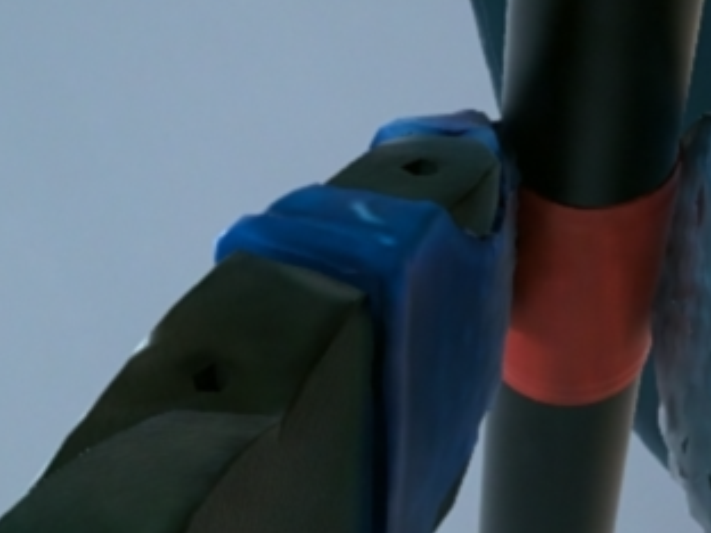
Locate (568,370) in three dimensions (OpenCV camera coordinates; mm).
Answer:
(15, 7, 120)

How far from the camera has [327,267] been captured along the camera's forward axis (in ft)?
0.29

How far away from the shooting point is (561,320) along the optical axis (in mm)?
116

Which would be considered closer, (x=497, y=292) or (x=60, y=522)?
(x=60, y=522)

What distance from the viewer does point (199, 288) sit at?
8.7 cm

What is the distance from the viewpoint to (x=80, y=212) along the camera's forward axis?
108.6cm

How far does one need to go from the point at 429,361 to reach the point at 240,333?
16mm

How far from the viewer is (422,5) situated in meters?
1.15

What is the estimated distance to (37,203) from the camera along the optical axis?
1088 millimetres

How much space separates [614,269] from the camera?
112 millimetres

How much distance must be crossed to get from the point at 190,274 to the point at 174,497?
1006 mm

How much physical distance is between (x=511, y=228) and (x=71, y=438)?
40 mm

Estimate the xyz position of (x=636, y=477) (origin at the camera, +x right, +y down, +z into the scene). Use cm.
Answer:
(16.5, 12.4, 102.1)

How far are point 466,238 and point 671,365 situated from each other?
0.080ft

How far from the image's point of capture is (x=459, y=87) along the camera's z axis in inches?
44.36

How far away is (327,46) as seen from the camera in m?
1.14

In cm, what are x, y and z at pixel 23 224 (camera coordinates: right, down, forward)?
(-20.6, -2.6, 108.2)

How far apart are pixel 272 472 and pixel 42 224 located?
1.02 meters
